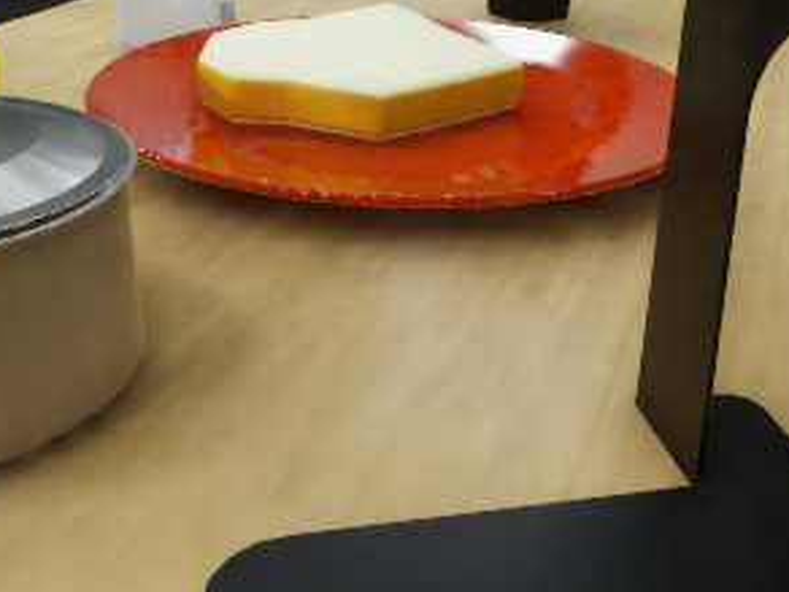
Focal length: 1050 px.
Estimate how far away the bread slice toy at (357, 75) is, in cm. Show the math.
Actual size ≈ 13.3 cm
Edges: (200, 98), (506, 54)
Apparent size = √((506 − 200)² + (98 − 54)²) = 309 px
Distance = focal length × actual size ÷ apparent size = 1050 × 13.3 ÷ 309 = 45.2 cm
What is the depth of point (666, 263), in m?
0.244
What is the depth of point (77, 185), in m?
0.237
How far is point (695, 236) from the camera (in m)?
0.226
